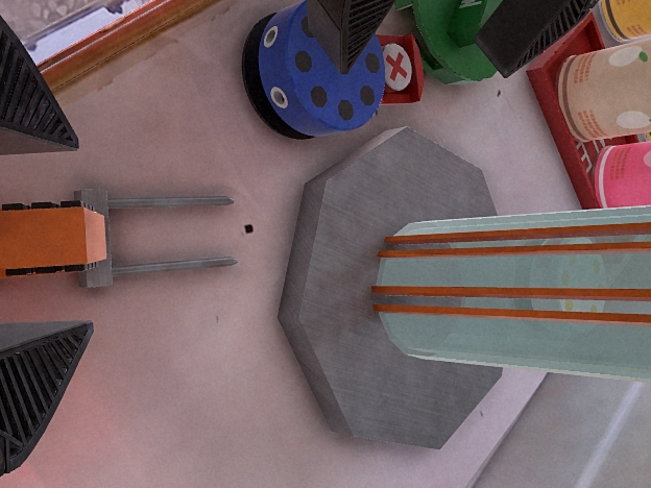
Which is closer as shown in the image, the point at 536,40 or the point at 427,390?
the point at 536,40

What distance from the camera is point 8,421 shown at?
15.4 centimetres

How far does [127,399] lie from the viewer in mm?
292

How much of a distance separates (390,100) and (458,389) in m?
0.16

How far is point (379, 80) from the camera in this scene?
343mm

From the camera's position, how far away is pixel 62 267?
0.22m

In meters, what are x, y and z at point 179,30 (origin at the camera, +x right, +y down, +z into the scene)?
(-0.061, -0.089, 0.313)

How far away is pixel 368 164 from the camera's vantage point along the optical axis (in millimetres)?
361

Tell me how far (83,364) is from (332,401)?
0.12 m

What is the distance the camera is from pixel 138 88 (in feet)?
0.98

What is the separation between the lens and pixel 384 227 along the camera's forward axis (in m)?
0.37

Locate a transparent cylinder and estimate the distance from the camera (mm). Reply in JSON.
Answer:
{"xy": [412, 363], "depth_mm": 377}

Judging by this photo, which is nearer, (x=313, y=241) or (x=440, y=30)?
(x=313, y=241)

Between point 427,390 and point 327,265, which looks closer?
point 327,265

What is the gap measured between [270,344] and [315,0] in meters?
0.15

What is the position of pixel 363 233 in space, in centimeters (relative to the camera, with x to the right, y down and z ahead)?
(1.8, -0.5, 35.7)

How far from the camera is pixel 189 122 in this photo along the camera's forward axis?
31.4 centimetres

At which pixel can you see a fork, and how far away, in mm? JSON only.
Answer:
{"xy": [30, 235], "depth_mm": 208}

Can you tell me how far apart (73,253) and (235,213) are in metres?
0.12
